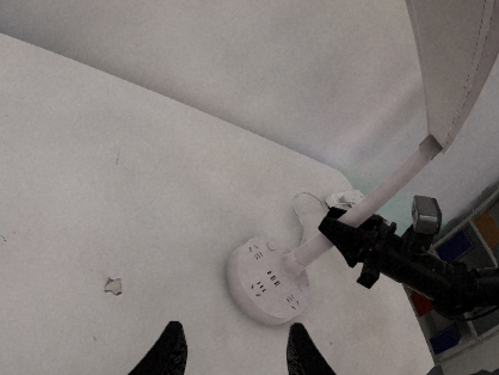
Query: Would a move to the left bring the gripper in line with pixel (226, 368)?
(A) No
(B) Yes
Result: B
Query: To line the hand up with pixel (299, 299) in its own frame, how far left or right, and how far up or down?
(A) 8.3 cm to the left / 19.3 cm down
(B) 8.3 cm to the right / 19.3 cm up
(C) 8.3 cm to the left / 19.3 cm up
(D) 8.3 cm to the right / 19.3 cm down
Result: D
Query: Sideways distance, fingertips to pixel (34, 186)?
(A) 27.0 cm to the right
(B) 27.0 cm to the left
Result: B
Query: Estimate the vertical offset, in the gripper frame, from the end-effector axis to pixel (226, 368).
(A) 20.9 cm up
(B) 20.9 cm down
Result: B
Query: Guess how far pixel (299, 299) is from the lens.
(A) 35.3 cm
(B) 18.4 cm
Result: A
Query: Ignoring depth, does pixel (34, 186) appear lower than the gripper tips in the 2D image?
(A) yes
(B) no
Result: B
